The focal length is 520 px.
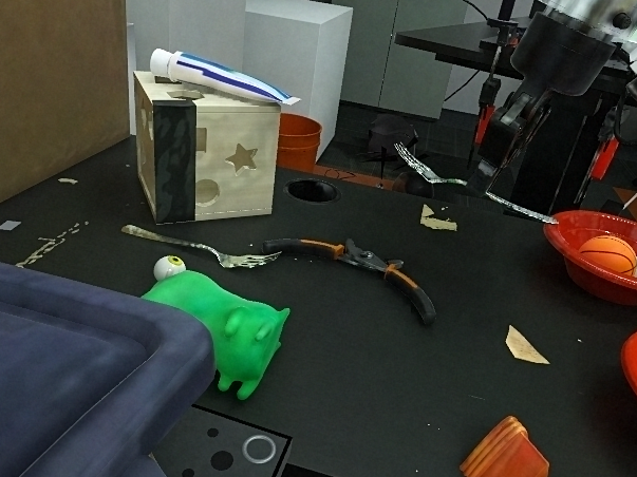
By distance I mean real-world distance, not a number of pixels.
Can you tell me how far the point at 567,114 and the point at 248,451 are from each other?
0.85 meters

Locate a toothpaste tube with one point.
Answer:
[199, 70]

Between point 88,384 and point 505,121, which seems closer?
point 88,384

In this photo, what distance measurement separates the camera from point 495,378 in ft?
1.48

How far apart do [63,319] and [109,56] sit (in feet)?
1.93

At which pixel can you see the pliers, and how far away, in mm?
[315, 247], 579 mm

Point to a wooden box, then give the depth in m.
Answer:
(179, 170), 0.579 m

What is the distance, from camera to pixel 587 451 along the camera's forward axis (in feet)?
1.30

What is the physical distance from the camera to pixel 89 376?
7.76 inches

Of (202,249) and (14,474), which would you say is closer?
(14,474)

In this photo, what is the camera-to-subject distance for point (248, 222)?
2.088ft

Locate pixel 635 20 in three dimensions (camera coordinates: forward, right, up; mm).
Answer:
(418, 256, 176)

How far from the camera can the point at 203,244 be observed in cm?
57.9

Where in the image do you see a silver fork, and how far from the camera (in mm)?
[426, 172], 578 mm

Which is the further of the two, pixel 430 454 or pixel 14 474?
pixel 430 454

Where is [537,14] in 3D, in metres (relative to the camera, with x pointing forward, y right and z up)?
(0.452, 0.190, 0.195)

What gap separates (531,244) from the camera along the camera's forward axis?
68.4 cm

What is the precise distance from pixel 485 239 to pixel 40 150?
0.57 m

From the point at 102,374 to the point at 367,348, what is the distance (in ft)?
0.97

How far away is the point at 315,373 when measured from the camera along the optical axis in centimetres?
43.0

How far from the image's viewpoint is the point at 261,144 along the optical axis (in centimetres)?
60.6
